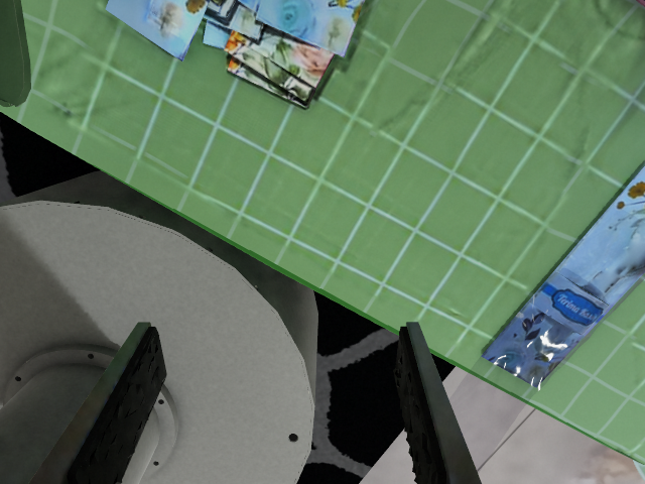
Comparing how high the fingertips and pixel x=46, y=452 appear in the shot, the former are higher.
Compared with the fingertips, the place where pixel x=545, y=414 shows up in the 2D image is lower.
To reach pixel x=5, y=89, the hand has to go left.
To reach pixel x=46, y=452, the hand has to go left.
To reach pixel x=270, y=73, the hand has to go left.
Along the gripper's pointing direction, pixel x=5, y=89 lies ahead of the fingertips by 0.027 m.
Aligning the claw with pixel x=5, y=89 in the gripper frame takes 0.082 m to the left and 0.080 m up.
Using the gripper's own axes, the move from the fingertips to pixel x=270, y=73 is 0.020 m to the left, 0.066 m up and 0.190 m forward.
